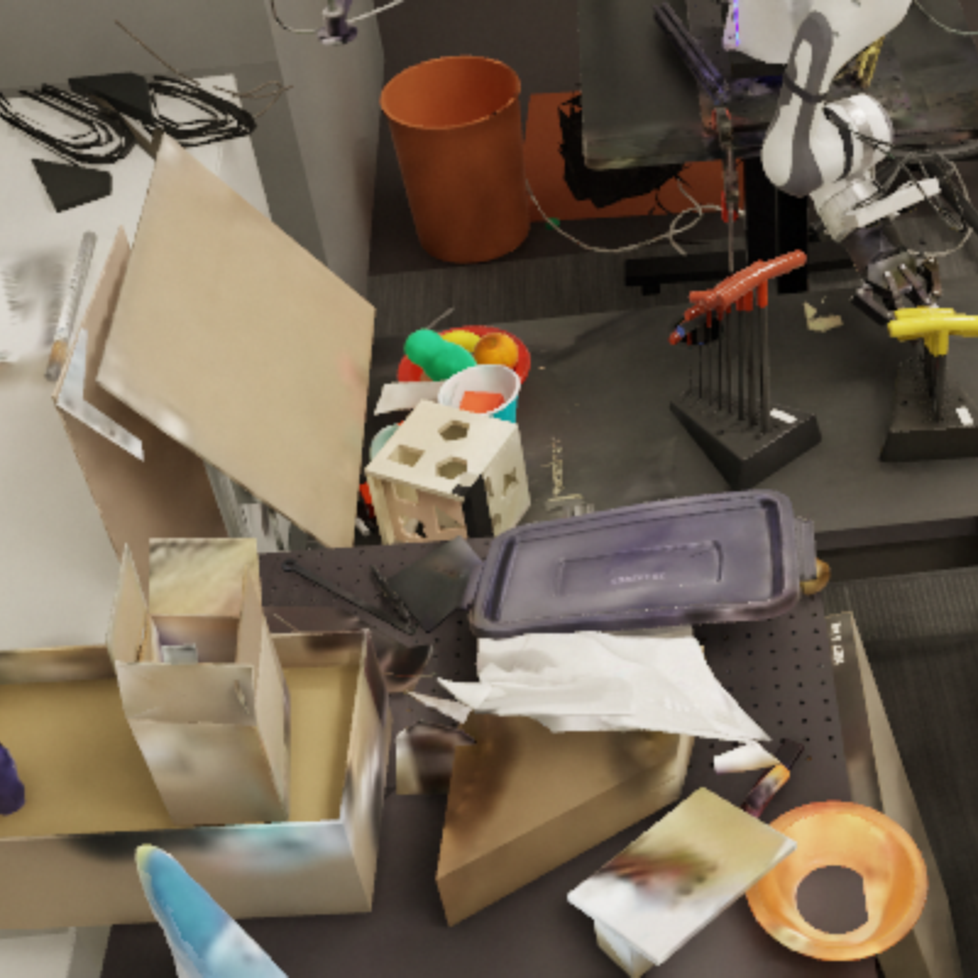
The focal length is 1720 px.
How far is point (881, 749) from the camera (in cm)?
209.2
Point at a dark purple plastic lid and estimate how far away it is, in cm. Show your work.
Position in the image: (761, 563)
Edges: (469, 576), (813, 550)
Span in pixels = sqrt((813 - 469)^2 + (576 - 550)^2) = 345 px
Real span ≈ 39.2 cm
Depth = focal length * real span / span in pixels = 1720 * 39.2 / 345 = 195.4 cm
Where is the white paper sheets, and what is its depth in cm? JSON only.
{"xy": [678, 683], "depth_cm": 174.1}
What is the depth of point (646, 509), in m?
2.04
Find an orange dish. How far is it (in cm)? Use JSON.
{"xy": [839, 834], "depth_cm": 171.0}
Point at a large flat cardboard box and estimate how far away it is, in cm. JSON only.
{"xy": [243, 326], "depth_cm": 221.1}
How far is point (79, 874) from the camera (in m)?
1.67
